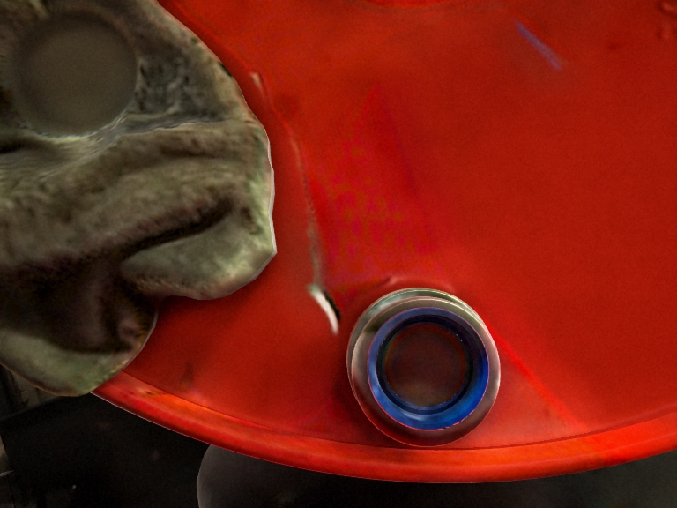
**What's the distance from my viewpoint to the blue bottle cap @ (420,351)? No need to be exact.**
17 centimeters.

**Tell me how far it is between the blue bottle cap @ (420,351) and point (231,6). No need to be exact.**
16 centimeters.

**how far away is point (385,144) from the camera in this shot
No need to be exact.**
21 centimeters.

**Depth to point (542,324), please. No need to be exact.**
20 centimeters.

